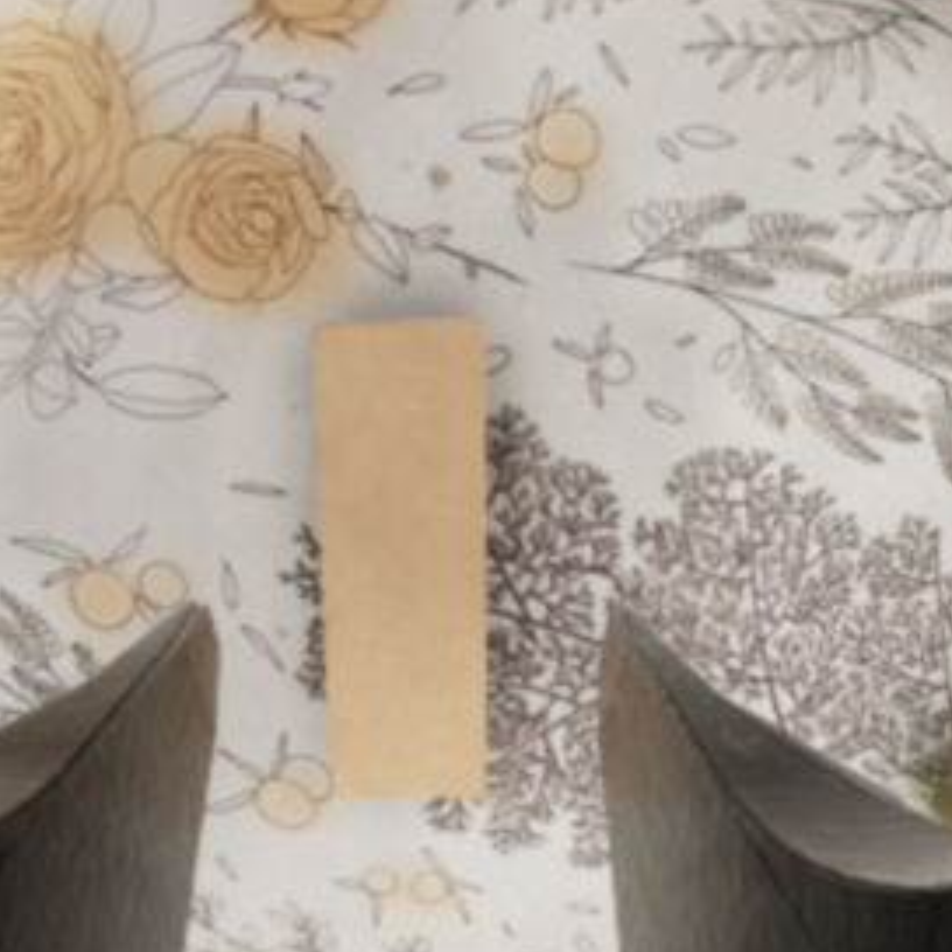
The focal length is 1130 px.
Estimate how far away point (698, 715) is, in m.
0.103
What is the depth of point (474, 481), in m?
0.167
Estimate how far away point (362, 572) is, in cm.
17.0
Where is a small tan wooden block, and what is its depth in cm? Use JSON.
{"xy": [404, 694], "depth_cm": 17.6}
